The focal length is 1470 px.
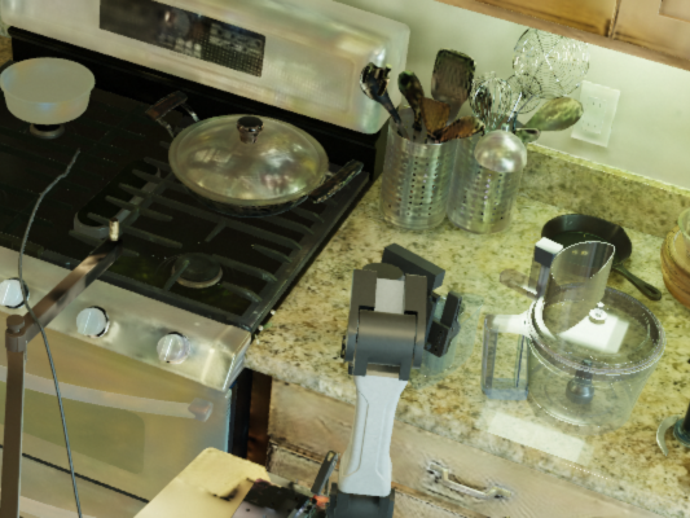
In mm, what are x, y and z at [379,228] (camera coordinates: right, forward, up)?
(61, 2556, 53)

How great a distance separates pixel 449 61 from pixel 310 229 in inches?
14.47

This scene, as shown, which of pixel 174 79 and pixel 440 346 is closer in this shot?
pixel 440 346

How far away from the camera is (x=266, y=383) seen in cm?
232.5

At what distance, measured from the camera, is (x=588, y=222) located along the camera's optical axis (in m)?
2.591

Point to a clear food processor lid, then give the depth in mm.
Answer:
[570, 279], 2204 mm

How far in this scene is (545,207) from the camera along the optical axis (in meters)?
2.657

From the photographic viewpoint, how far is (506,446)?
84.83 inches

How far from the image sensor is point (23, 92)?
2.725 meters

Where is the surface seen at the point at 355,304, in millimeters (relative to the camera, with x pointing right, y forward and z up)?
(12, 1730, -54)

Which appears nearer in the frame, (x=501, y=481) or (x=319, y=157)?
(x=501, y=481)

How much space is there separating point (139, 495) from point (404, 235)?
63.0 centimetres

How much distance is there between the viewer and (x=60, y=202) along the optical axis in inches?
96.98

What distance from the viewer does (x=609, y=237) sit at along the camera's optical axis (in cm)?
257.9

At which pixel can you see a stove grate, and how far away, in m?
[251, 320], 2.286 m

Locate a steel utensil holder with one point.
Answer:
(395, 158)

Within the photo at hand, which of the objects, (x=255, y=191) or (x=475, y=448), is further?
(x=255, y=191)

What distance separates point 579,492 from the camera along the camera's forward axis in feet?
7.105

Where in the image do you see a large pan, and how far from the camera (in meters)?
[334,181], 2.418 meters

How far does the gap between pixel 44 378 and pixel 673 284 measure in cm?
103.7

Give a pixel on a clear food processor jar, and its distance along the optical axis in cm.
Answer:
[545, 390], 215.7 cm

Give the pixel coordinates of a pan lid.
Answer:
[207,162]

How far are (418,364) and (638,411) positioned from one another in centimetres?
64.2
